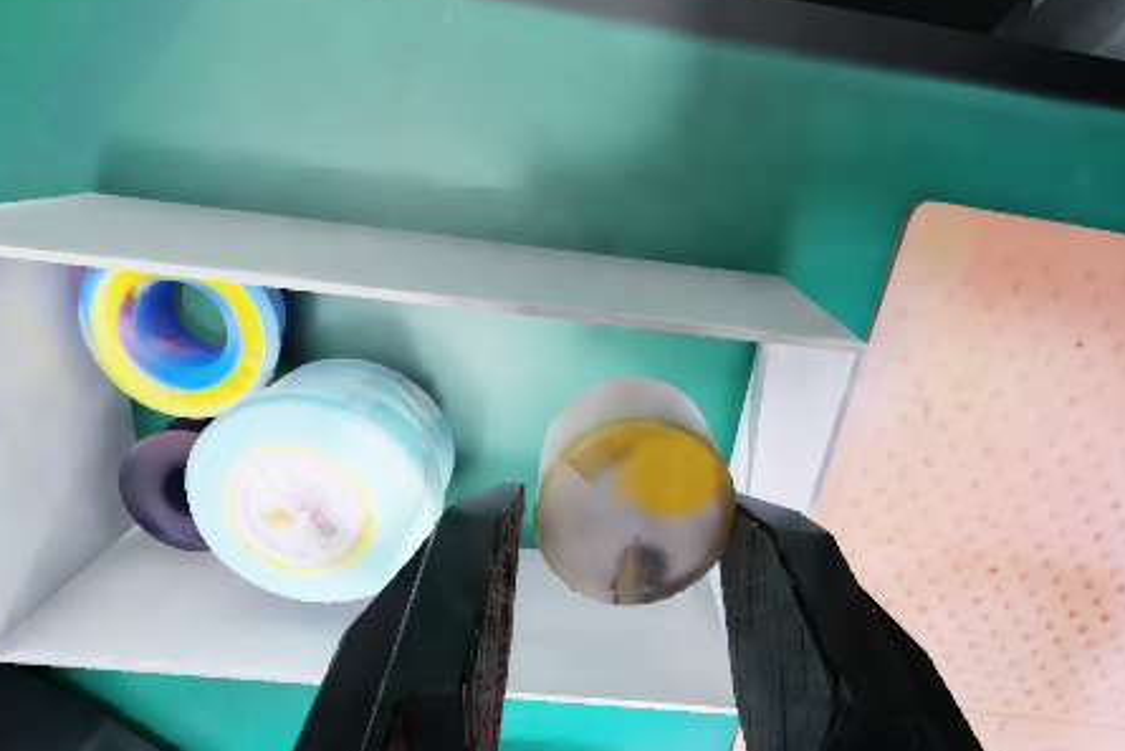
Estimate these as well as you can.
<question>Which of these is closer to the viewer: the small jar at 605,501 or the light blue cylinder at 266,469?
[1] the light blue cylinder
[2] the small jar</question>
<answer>2</answer>
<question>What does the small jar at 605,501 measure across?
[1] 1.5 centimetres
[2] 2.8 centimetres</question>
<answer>2</answer>
